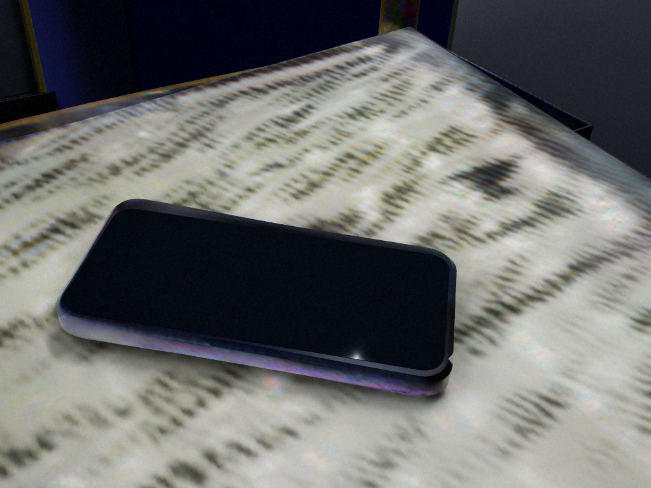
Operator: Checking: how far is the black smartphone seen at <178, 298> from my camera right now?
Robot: 26.3 cm
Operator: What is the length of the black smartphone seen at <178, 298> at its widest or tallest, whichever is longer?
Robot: 14.0 cm
